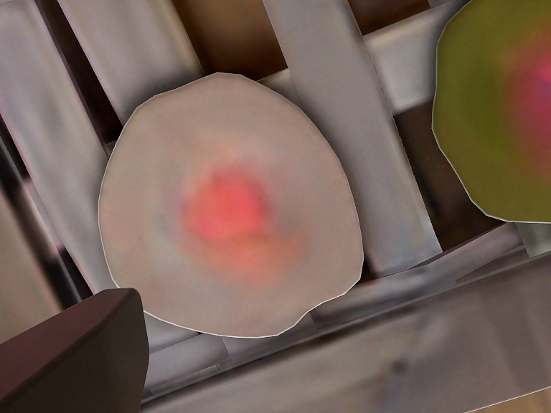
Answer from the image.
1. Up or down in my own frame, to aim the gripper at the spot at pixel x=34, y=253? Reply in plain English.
In the tool frame, pointing straight at the spot at pixel x=34, y=253 requires the gripper to move down.
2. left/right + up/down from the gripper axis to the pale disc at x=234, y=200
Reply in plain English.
In the gripper's frame, pointing the fingers straight at the pale disc at x=234, y=200 calls for a shift of 39 millimeters left and 22 millimeters down.
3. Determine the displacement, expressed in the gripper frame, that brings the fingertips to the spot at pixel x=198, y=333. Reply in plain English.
To touch the spot at pixel x=198, y=333, the robot must shift its gripper 50 millimeters left, 59 millimeters down and 96 millimeters forward.
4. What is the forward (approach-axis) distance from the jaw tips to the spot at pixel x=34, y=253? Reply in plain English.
The remaining forward travel before the fingers are even with the spot at pixel x=34, y=253 is 94 millimeters.
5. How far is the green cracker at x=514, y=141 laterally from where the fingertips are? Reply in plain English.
Taken left-right from the claw, the green cracker at x=514, y=141 is located 26 millimeters right.
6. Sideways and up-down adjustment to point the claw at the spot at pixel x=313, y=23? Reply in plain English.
Before approaching the spot at pixel x=313, y=23, the arm must first move 20 millimeters left and 19 millimeters up.
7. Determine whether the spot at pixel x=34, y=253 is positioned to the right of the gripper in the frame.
No
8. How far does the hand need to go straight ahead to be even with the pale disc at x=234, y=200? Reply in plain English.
In the gripper's forward direction, the gap from the tips to the pale disc at x=234, y=200 measures 96 millimeters.
